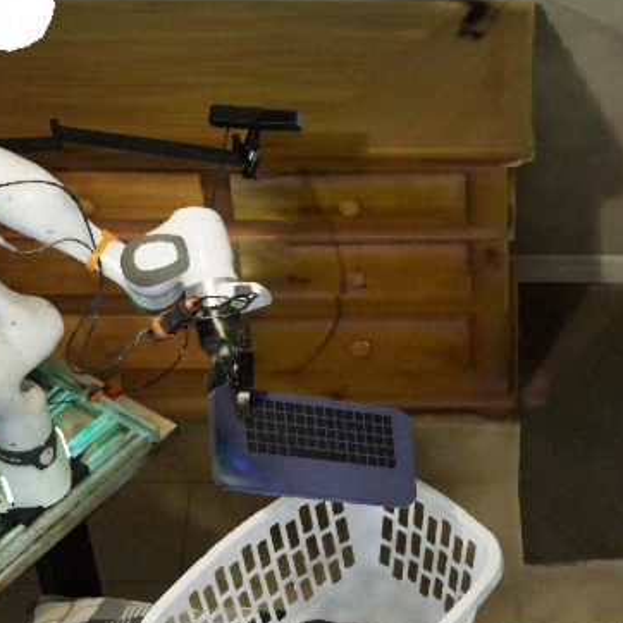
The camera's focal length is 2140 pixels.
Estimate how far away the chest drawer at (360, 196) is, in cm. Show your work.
Actual size ≈ 50.9 cm
Endpoints: (232, 196), (468, 196)
Size in the image = 468 - 232 = 236 px
Depth = focal length * actual size / size in the image = 2140 * 50.9 / 236 = 461.6 cm
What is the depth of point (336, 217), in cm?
468.1
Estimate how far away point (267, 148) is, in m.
4.503
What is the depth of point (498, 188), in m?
4.631
